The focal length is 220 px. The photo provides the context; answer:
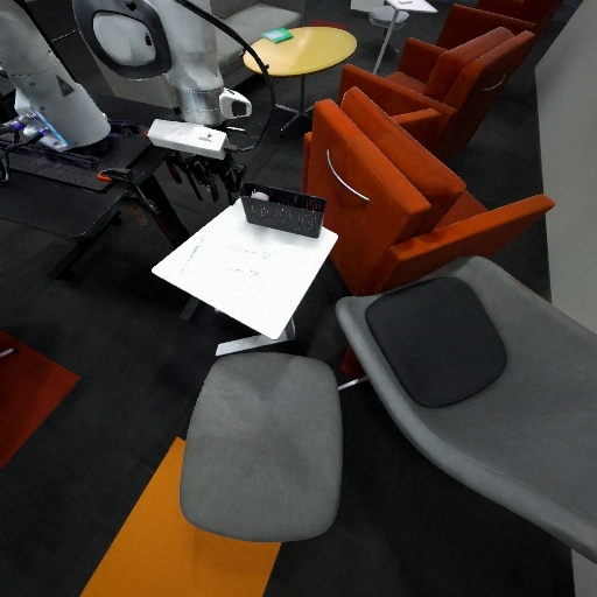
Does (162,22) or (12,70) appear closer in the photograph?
(162,22)

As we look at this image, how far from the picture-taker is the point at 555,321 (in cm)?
74.9

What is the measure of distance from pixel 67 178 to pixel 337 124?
2.931ft

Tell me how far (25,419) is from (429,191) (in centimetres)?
198.3

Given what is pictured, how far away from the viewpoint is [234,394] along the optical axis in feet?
2.431

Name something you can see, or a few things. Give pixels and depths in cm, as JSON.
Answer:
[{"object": "black rack", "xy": [283, 213], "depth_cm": 65.2}, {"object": "footstool", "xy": [286, 411], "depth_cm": 71.6}, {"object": "grey lounge chair", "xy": [504, 401], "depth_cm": 72.8}, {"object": "orange armchair", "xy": [380, 216], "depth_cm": 77.4}]

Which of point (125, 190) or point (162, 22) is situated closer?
point (162, 22)

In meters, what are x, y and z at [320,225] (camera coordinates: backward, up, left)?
(-0.662, 0.223, -0.066)

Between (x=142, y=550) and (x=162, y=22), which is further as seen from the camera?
(x=142, y=550)

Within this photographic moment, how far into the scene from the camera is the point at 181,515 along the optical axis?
2.965 feet

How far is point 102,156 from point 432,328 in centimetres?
124.8

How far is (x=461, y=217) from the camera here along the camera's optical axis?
1.117m

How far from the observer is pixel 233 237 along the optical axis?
0.705 meters

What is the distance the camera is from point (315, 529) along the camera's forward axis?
0.581 meters

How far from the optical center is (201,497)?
60.9 cm

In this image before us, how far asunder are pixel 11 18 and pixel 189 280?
23.42 inches

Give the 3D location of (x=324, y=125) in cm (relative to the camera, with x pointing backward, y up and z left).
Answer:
(-89.7, 71.6, -10.8)

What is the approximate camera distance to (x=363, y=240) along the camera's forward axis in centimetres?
92.4
